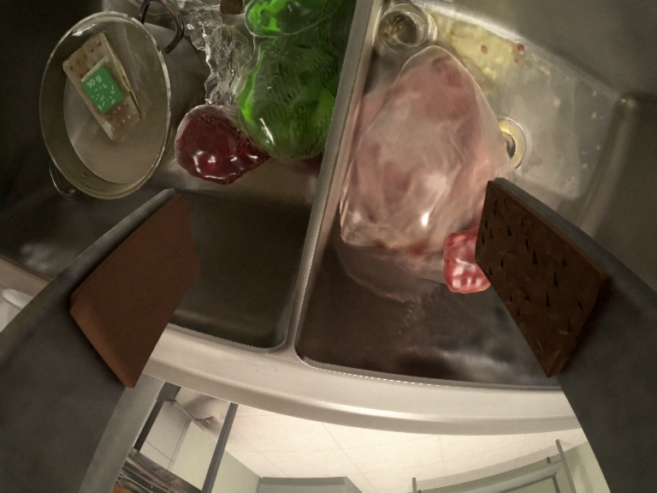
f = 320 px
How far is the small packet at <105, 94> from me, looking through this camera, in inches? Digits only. 11.9
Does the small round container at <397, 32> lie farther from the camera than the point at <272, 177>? No
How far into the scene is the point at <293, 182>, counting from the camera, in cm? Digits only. 47.0
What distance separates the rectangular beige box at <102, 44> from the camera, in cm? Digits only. 26.6
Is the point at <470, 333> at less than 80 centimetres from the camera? Yes
